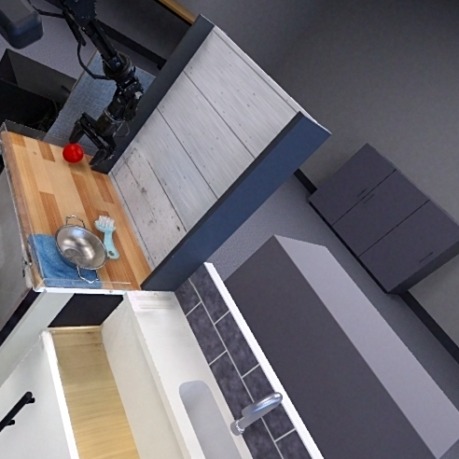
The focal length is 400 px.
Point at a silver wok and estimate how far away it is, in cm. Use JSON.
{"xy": [69, 247], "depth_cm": 68.4}
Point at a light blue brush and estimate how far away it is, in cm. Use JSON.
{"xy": [101, 223], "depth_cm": 78.0}
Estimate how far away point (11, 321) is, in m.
0.895
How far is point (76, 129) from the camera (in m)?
0.782
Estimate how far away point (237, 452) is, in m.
0.603
